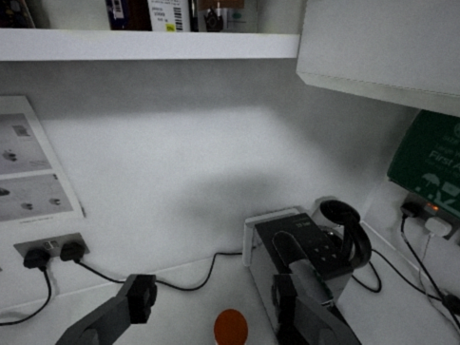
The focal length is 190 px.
Input: which closer to fingertip, the surface at (116, 52) or the surface at (138, 188)
Output: The surface at (116, 52)
Input: I need the distance between the fingertips and the canister lid at (226, 332). (in centimetres)
Output: 42.8 centimetres
Input: vertical gripper-frame offset to the surface at (370, 89)? (in centimetres)
Output: 11.7 centimetres up
